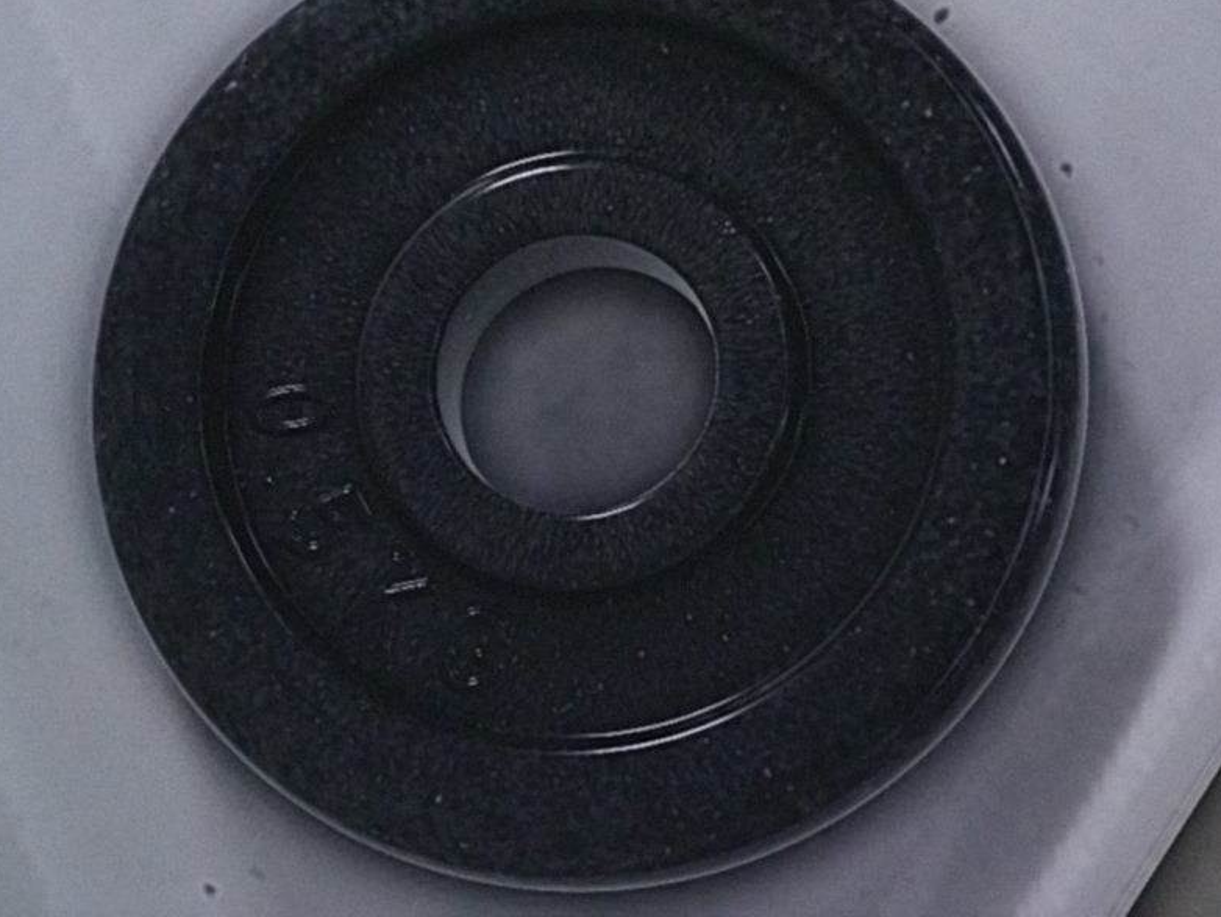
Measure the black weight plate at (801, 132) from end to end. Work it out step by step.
Real size: about 9.4 cm
Opposite edges: (234, 751), (944, 40)
Apparent size = sqrt((944 - 234)^2 + (751 - 40)^2) = 1005 px
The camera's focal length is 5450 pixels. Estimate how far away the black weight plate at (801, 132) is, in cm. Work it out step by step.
Distance = focal length * real size / apparent size = 5450 * 9.4 / 1005 = 51.0 cm
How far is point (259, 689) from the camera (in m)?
0.504
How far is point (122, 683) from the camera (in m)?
0.521
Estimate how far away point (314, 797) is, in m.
0.503
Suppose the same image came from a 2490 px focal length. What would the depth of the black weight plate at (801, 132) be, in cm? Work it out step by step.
Distance = focal length * real size / apparent size = 2490 * 9.4 / 1005 = 23.3 cm
